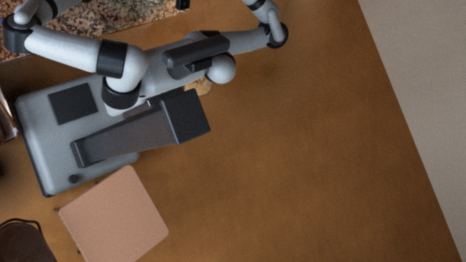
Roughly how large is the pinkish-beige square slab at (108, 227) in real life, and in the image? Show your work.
True span: about 35.0 cm
Opposite edges: (77, 247), (152, 200)
Span in the image = sqrt((152 - 77)^2 + (247 - 200)^2) = 89 px
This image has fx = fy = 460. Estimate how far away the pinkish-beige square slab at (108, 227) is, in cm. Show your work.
Distance from the camera = focal length * true span / span in the image = 460 * 35.0 / 89 = 180.9 cm
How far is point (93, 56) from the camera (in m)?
1.03
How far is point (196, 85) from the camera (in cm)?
264.2
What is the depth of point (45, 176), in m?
2.03
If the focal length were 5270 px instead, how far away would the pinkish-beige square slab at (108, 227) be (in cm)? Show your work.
Distance from the camera = focal length * true span / span in the image = 5270 * 35.0 / 89 = 2072.5 cm
